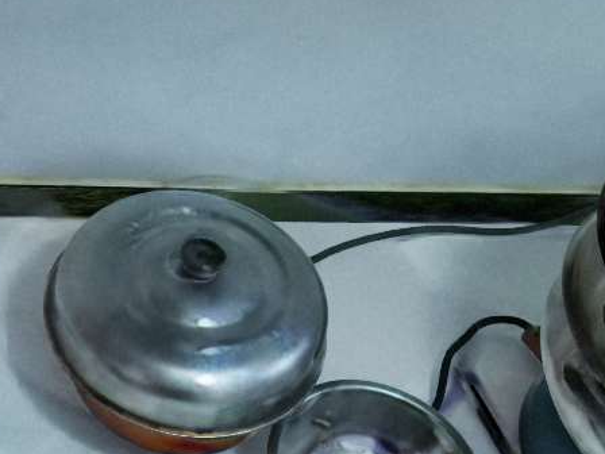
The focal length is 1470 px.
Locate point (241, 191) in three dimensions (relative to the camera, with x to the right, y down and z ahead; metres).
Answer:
(-0.065, -0.038, 1.560)

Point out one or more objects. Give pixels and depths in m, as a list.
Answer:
- lidded cooking pot (141, 292): 1.283 m

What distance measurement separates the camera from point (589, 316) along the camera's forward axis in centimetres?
130.6

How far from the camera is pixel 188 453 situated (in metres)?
1.34

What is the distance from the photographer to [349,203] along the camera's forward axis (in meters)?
1.62

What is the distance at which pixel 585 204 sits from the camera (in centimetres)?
173.3

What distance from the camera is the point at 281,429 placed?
1.33 m

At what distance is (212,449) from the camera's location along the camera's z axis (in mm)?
1343

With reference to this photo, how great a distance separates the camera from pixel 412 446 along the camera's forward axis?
1.41 m

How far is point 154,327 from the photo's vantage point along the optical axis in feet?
4.15
